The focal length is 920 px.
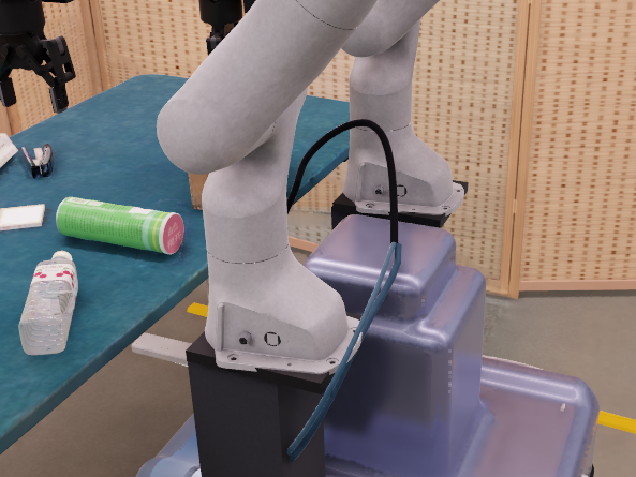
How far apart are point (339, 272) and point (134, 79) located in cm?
118.1

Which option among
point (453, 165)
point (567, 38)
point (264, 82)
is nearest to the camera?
point (264, 82)

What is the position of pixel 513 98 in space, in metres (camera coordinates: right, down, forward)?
(0.531, -0.382, 2.493)

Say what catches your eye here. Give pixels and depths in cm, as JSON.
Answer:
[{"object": "green chips can", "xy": [106, 225], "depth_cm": 153.8}, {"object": "clear plastic water bottle", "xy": [61, 286], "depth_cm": 134.1}, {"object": "white square tile", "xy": [25, 218], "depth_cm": 166.2}]

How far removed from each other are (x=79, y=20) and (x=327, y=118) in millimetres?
1202

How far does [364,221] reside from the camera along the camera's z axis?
5.109 feet

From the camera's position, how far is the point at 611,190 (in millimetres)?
2580

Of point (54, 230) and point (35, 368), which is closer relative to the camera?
point (35, 368)

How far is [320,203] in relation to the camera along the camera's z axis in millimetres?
2911

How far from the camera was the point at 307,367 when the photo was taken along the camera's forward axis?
1.210 metres

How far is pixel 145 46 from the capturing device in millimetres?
2935

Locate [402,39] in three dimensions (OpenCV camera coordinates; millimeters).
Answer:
(145, -341, 1570)

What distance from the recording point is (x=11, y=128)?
2.645m

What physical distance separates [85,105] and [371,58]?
35.45 inches

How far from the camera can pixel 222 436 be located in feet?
4.359

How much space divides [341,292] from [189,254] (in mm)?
278

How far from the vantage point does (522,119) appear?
8.202 ft

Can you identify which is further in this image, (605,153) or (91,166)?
(605,153)
